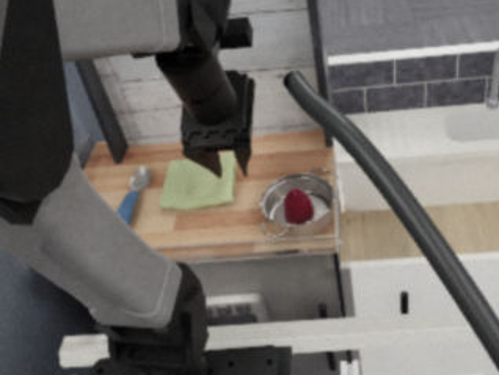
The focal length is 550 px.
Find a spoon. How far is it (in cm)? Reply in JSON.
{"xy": [143, 173], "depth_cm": 83.7}
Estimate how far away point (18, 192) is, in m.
0.26
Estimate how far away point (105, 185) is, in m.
0.83
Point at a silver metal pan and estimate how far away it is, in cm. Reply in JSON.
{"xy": [317, 189], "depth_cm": 76.3}
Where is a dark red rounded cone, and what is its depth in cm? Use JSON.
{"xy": [295, 212], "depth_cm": 71.6}
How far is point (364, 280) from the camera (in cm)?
83.5
